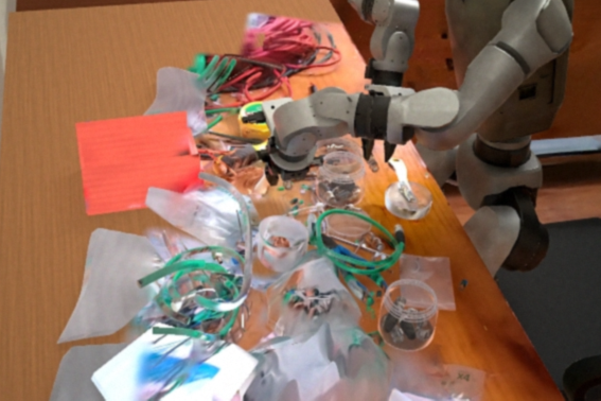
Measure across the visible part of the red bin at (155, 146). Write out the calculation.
Physical span ≈ 16.6 cm
Edge pixels: (81, 169), (200, 154)
Span in pixels = √((200 - 81)² + (169 - 154)²) = 120 px
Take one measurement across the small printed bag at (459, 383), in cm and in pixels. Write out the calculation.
Physical span ≈ 4.6 cm
Edge pixels: (442, 380), (481, 387)
Span in pixels = √((481 - 442)² + (387 - 380)²) = 40 px
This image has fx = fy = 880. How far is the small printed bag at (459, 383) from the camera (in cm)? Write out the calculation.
Distance from the camera = focal length × physical span / span in pixels = 880 × 4.6 / 40 = 101.2 cm
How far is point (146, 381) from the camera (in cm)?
100.4
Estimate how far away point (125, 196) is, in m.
1.27
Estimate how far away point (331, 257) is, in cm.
117.3
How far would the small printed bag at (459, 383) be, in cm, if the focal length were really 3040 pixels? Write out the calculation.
Distance from the camera = focal length × physical span / span in pixels = 3040 × 4.6 / 40 = 349.6 cm
